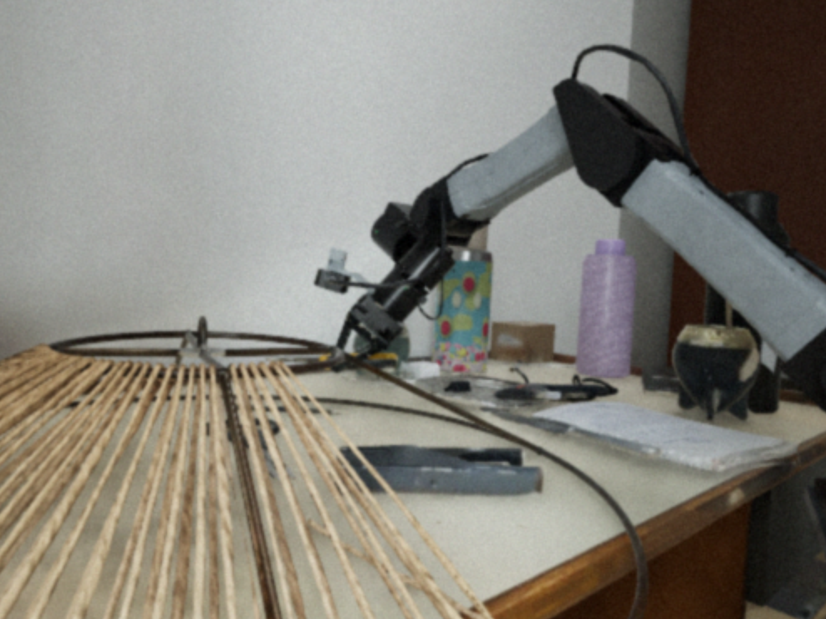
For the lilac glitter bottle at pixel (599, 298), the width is 9 cm.
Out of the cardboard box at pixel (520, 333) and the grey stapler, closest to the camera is the grey stapler.
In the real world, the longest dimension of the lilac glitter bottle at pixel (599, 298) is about 22 cm.
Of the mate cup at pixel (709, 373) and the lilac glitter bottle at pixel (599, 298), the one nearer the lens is the mate cup.
